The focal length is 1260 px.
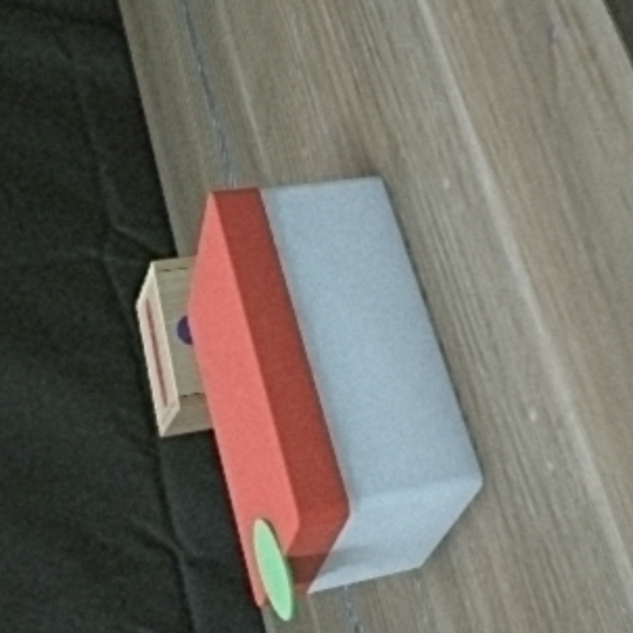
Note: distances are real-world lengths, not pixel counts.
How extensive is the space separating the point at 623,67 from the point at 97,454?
0.742m

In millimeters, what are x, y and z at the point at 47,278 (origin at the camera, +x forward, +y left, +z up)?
(1093, 227, 32)

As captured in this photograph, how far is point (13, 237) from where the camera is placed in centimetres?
110.6

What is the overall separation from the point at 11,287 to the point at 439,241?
2.102 ft

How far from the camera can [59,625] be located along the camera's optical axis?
3.192 ft

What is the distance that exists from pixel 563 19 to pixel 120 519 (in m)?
0.706

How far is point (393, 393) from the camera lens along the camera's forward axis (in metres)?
0.522

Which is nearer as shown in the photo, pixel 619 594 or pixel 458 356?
pixel 619 594

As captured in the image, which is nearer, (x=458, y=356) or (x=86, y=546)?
(x=458, y=356)

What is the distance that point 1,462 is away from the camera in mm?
1021

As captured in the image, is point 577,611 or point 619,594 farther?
point 577,611

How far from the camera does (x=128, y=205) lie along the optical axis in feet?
3.713

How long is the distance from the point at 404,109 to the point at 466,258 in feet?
0.268

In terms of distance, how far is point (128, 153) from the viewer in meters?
1.154

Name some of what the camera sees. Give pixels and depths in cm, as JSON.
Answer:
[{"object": "green disc", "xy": [272, 560], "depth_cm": 53.3}]

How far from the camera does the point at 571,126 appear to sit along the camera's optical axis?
40.0cm

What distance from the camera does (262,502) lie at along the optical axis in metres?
0.543

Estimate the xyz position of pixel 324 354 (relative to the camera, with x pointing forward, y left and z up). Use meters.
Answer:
(0.526, -0.004, -0.016)
